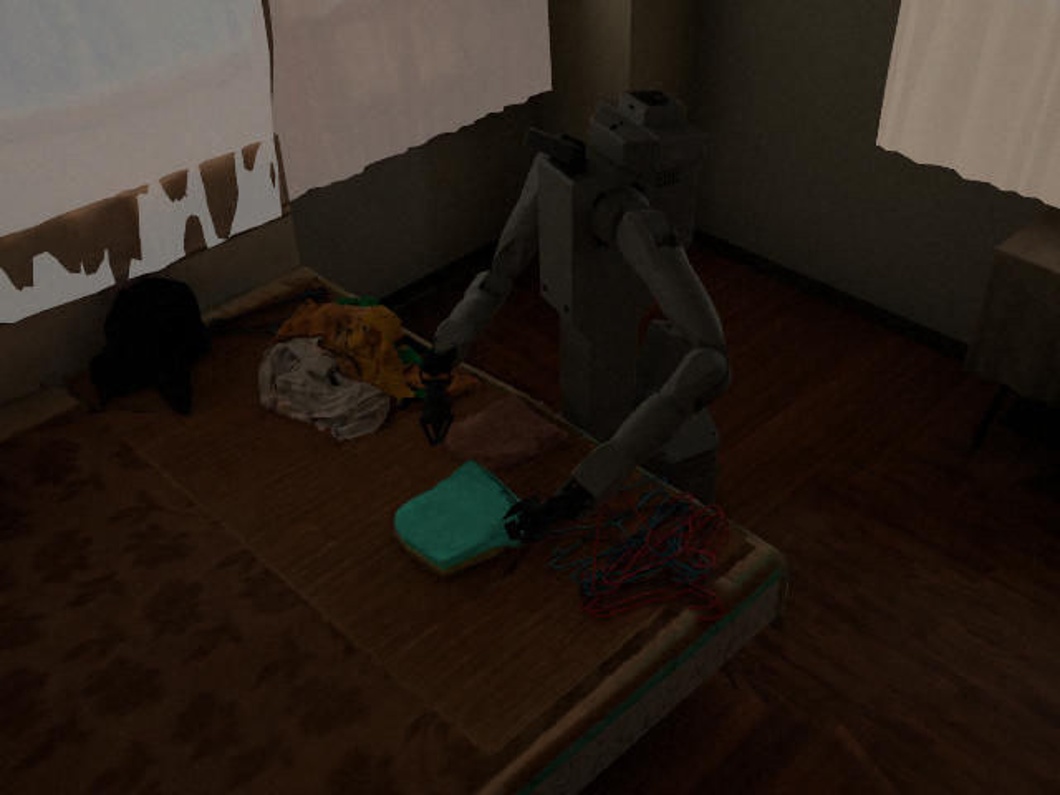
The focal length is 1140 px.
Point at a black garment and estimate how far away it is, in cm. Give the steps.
Pixel: (149, 333)
Endpoints: (138, 390), (176, 281)
Size in the image = sqrt((176 - 138)**2 + (390 - 281)**2) = 115 px
Actual size ~ 35.8 cm
Distance = focal length * actual size / size in the image = 1140 * 35.8 / 115 = 354.9 cm
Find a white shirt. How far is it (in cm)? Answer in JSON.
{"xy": [302, 366], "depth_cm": 340.4}
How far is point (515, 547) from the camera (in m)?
2.844
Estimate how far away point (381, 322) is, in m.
3.419
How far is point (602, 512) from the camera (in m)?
2.962
